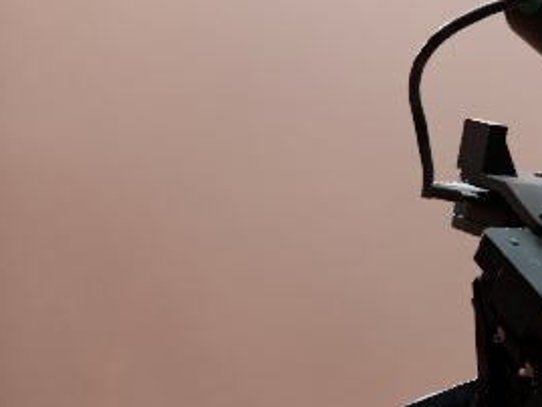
**how far is it the point at <248, 248> to the point at <410, 3>
[m]**
0.32

**Need depth of the point at <299, 218> from the camera. [m]**
1.37

**What distance is there between the point at <43, 240> and the point at <262, 103>? [m]**
0.29

**I'm checking: the point at <410, 3> further than 2.7 metres from the camera?**
No.

**What's the depth of the point at <262, 103> in this frame? [m]**
1.37

**Estimate the distance from the camera to the point at <248, 248>. [m]**
1.38

**Where along the depth axis is the point at <220, 295>, counting from the camera? [m]**
1.39

